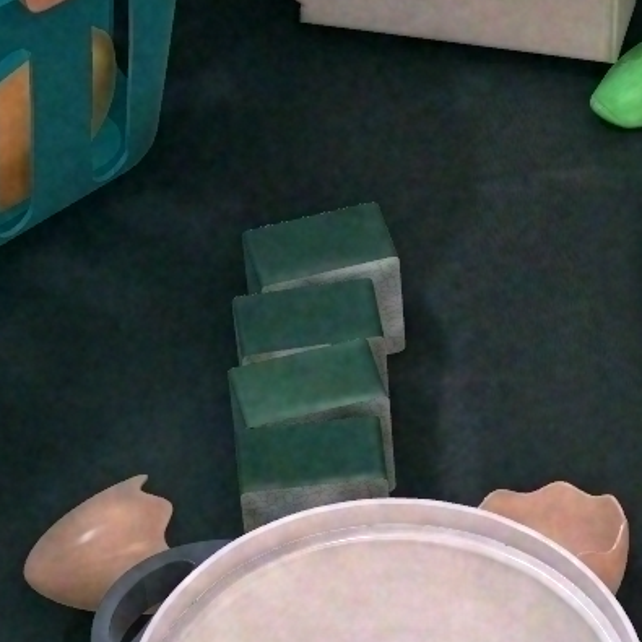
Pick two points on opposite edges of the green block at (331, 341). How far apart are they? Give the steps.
True size ≈ 3.7 cm
Endpoints: (237, 352), (383, 335)
Size in pixels = √((383 - 237)² + (352 - 335)²) = 147 px
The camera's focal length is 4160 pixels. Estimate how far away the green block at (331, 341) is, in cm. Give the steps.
Depth = focal length · true size / size in pixels = 4160 · 3.7 / 147 = 104.7 cm
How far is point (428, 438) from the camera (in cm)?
108.8
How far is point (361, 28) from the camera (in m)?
1.181
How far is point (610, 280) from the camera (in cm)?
112.2
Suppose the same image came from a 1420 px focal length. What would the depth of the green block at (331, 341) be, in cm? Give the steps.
Depth = focal length · true size / size in pixels = 1420 · 3.7 / 147 = 35.7 cm
